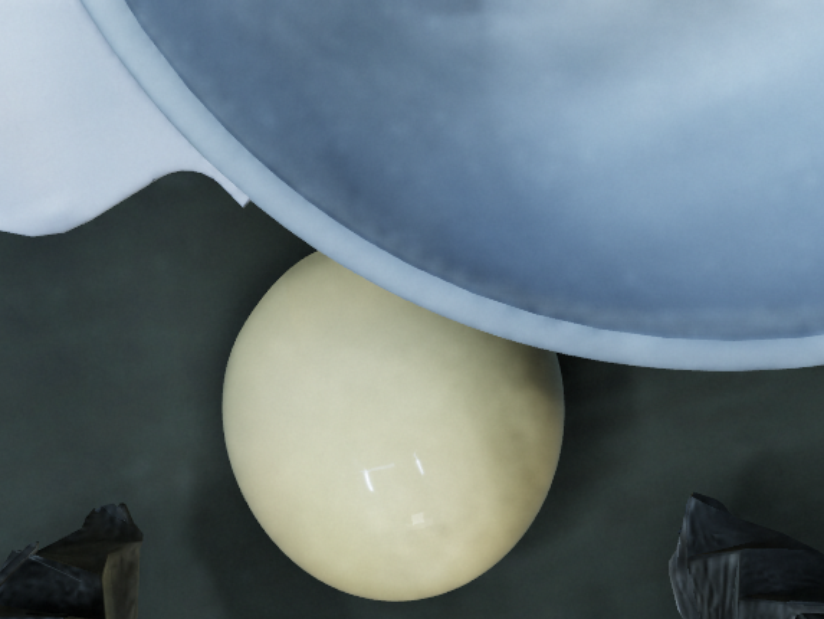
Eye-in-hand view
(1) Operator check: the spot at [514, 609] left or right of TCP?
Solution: To grasp the spot at [514, 609], the jaws have to slide right.
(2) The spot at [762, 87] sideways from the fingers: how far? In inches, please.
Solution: The lateral offset of the spot at [762, 87] from the gripper fingertips is 1.5 inches to the right.
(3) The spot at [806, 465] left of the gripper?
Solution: no
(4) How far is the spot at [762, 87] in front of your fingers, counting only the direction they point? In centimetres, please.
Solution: Only counting the approach direction, the spot at [762, 87] is forward of the fingertip plane by 1.9 centimetres.
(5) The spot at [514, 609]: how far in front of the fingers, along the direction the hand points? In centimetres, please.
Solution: Moving straight along its axis, the tool tip reaches the level of the spot at [514, 609] after 0.9 centimetres.
